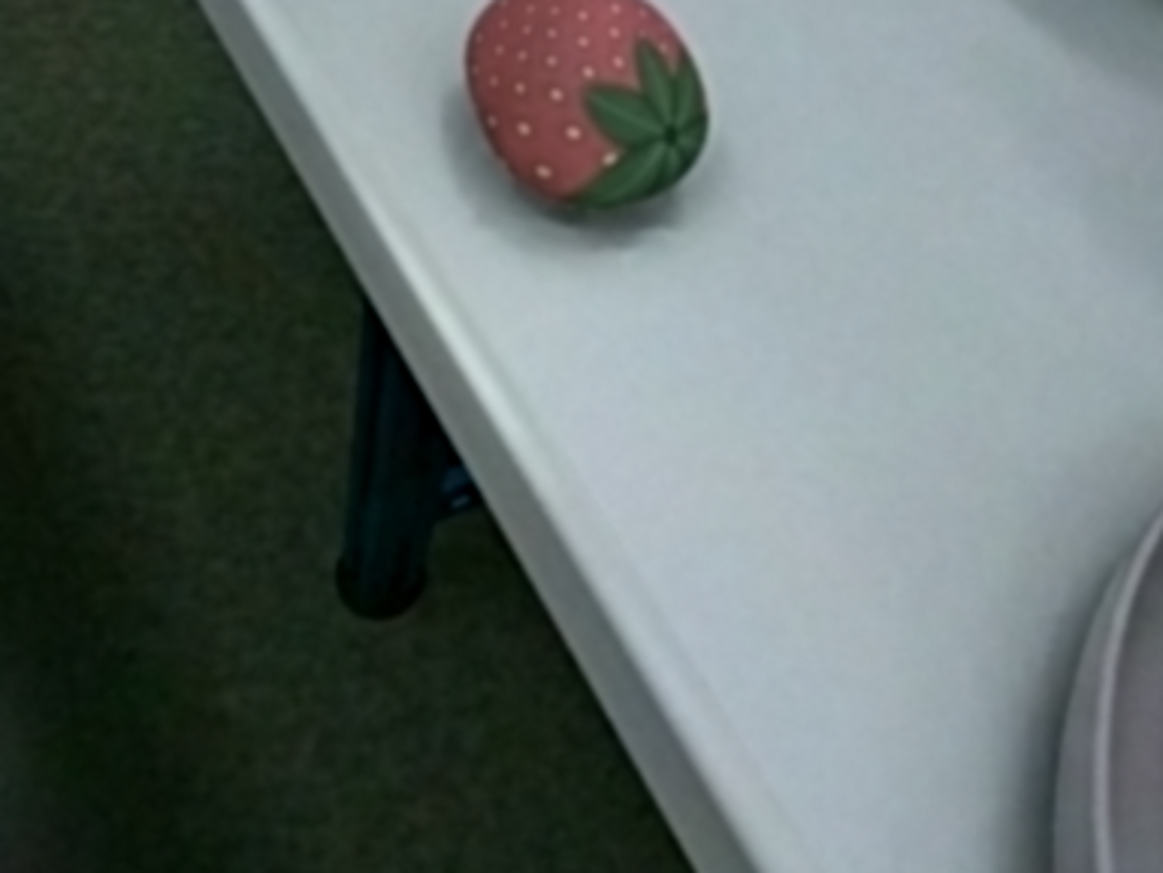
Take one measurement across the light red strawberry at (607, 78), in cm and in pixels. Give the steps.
True size ≈ 4.7 cm
Edge pixels: (486, 139), (682, 41)
Size in the image = sqrt((682 - 486)^2 + (139 - 41)^2) = 219 px
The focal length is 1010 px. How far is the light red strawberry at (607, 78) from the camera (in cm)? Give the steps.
Depth = focal length * true size / size in the image = 1010 * 4.7 / 219 = 21.7 cm
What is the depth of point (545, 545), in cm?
18.8
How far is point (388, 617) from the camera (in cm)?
75.1
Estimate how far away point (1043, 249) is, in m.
0.260
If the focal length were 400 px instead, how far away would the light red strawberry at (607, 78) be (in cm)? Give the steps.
Depth = focal length * true size / size in the image = 400 * 4.7 / 219 = 8.6 cm
